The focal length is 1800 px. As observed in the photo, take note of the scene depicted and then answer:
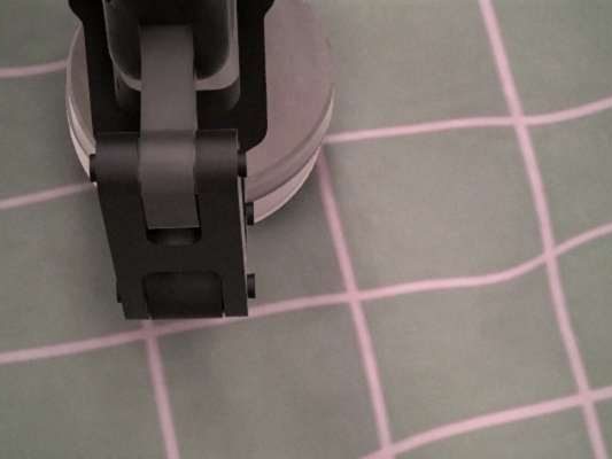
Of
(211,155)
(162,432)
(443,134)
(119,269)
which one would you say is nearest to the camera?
(211,155)

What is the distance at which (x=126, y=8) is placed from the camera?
0.31 metres

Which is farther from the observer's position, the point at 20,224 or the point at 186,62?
the point at 20,224

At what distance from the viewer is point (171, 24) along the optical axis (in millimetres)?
316

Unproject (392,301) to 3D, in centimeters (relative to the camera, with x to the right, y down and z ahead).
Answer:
(2.1, 1.7, 43.0)

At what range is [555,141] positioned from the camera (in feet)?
1.46

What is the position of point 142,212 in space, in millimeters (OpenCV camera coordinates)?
(-29, -3, 315)

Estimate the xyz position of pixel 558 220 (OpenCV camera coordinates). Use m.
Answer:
(0.061, -0.002, 0.437)

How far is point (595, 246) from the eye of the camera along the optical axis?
435 millimetres

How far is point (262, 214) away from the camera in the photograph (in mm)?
431

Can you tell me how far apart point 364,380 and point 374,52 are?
0.09m

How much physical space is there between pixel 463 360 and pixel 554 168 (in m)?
0.06

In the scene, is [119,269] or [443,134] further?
[443,134]

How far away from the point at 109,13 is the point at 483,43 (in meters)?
0.16

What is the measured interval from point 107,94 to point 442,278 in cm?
11.8

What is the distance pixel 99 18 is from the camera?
13.33 inches

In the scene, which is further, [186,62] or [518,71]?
[518,71]

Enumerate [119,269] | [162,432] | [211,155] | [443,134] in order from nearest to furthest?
1. [211,155]
2. [119,269]
3. [162,432]
4. [443,134]

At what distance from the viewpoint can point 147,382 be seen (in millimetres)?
423

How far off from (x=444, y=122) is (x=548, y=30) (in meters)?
0.04

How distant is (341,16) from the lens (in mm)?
458

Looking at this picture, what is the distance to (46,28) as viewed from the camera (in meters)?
0.46
